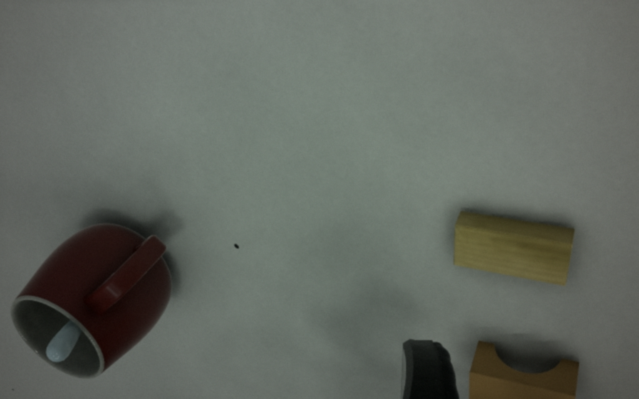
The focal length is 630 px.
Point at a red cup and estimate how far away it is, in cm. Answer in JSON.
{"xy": [106, 268], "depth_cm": 42.4}
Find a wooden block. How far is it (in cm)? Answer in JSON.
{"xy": [524, 248], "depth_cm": 32.2}
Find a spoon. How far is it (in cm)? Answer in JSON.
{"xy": [58, 347], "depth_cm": 37.1}
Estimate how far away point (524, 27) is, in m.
0.274
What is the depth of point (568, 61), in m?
0.274
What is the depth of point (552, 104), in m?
0.288
